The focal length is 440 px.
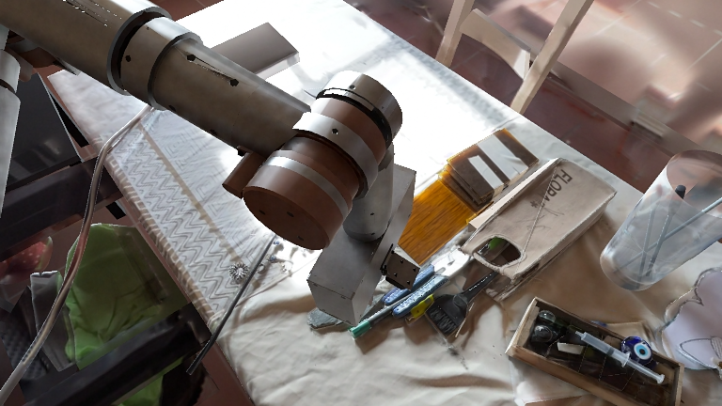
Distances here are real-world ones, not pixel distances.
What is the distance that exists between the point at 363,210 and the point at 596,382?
0.512 m

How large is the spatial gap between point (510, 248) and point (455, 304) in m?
0.160

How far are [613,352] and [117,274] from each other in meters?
1.079

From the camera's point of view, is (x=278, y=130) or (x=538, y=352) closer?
(x=278, y=130)

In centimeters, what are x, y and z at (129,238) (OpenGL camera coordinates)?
(-61.3, -9.3, -115.7)

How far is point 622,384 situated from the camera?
630 mm

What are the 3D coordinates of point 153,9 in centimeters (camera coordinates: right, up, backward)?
(-12.1, 11.3, -25.6)

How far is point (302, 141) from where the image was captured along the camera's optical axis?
239mm

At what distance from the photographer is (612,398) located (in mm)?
638

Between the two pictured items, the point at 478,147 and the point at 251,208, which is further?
the point at 478,147

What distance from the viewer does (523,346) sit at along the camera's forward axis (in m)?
0.674

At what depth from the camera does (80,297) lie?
41.76 inches

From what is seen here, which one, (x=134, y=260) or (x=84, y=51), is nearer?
(x=84, y=51)

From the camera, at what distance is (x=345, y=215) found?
24.4 cm

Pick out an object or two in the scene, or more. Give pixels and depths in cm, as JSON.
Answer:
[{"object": "long beige container", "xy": [578, 204], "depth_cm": 75.5}, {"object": "thin curved strand", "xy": [34, 349], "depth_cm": 69.4}]

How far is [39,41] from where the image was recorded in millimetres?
256

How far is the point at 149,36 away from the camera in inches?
9.56

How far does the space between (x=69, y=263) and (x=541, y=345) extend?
1124mm
